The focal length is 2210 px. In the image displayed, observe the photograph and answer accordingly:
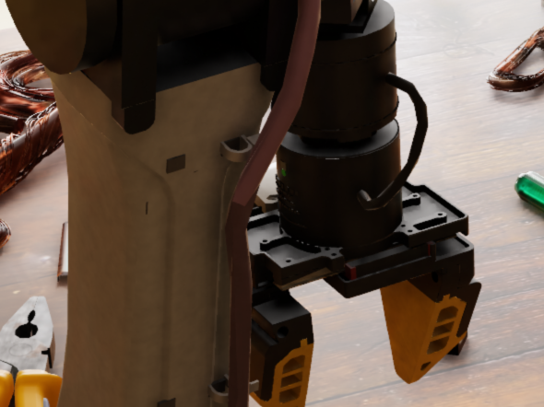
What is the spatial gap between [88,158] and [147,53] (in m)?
0.064

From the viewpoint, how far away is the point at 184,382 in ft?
2.476

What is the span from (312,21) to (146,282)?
0.356ft

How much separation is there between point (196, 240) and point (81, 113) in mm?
61

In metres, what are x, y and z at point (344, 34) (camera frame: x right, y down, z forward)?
(0.031, -0.073, 0.958)

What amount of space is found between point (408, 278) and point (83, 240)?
0.302 metres

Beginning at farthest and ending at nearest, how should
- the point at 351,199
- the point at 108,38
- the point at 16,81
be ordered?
the point at 16,81 → the point at 351,199 → the point at 108,38

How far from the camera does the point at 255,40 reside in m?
0.686

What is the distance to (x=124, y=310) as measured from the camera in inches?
28.70

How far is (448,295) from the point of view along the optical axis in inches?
40.66

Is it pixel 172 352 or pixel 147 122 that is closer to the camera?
pixel 147 122

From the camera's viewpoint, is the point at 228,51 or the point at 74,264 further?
the point at 74,264

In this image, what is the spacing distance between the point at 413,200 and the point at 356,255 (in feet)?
0.174

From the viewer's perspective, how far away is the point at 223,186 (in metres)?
0.713

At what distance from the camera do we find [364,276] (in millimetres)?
1000

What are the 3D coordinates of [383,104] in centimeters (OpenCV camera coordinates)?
(4.9, -4.4, 97.7)

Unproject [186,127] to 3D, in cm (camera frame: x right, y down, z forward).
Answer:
(-2.7, -2.4, 68.8)

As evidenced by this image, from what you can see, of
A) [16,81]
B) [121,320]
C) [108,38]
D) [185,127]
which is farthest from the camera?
[16,81]

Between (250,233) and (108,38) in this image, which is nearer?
(108,38)

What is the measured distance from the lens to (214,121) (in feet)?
2.273

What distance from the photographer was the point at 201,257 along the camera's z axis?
724 millimetres

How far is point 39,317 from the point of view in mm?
1194

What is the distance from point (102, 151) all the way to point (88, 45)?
58 millimetres
